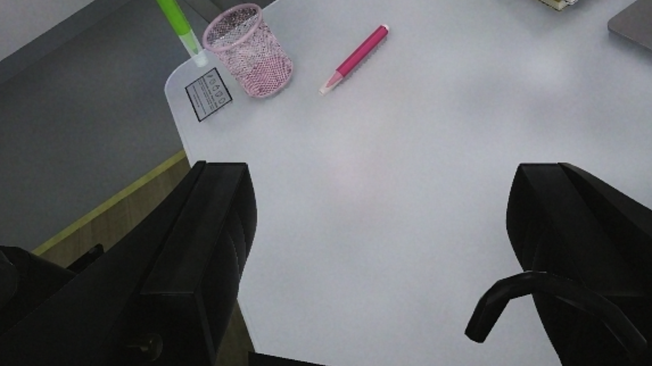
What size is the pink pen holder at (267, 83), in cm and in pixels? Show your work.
Real size ≈ 12.4 cm
Edge pixels: (220, 14), (284, 85)
Apparent size = √((284 − 220)² + (85 − 14)²) = 96 px
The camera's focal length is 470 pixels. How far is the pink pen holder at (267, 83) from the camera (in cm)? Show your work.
Distance from the camera = focal length × real size / apparent size = 470 × 12.4 / 96 = 60.7 cm
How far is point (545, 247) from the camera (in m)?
0.09
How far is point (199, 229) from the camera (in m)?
0.09
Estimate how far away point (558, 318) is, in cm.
8.2
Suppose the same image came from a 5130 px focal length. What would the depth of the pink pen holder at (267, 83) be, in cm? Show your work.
Distance from the camera = focal length × real size / apparent size = 5130 × 12.4 / 96 = 662.6 cm
